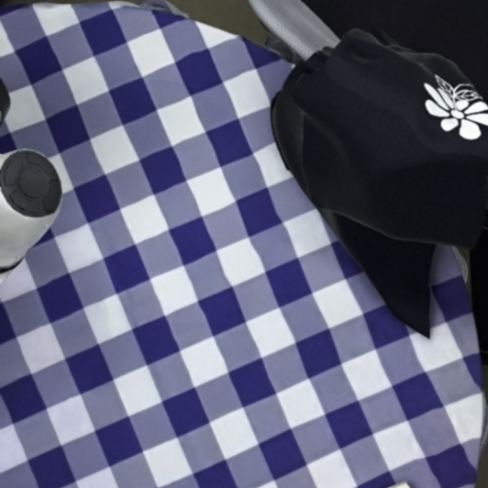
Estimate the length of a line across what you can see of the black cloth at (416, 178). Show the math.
Physical size ≈ 26.5 cm
Endpoints: (322, 49), (468, 249)
Apparent size = √((468 - 322)² + (249 - 49)²) = 248 px
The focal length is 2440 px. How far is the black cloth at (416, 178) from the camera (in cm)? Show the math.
Distance from the camera = focal length × physical size / apparent size = 2440 × 26.5 / 248 = 260.7 cm
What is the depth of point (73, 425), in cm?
270.5
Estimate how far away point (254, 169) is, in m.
2.757
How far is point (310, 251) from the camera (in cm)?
274.1
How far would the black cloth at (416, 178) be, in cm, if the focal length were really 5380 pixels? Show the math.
Distance from the camera = focal length × physical size / apparent size = 5380 × 26.5 / 248 = 574.9 cm
